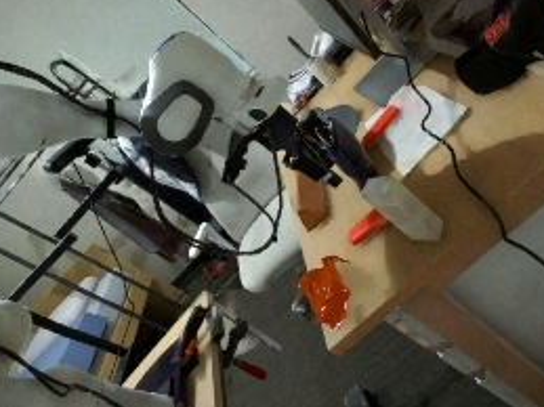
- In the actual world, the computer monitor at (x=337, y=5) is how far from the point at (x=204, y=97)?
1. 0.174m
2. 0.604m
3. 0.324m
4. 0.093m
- 3. 0.324m
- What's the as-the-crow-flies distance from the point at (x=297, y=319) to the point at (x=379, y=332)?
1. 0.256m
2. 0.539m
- 2. 0.539m
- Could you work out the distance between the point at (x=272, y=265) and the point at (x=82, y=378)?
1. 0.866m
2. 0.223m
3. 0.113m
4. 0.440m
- 1. 0.866m
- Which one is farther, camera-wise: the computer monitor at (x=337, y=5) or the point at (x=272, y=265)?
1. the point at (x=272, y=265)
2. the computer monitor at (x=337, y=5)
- 1. the point at (x=272, y=265)
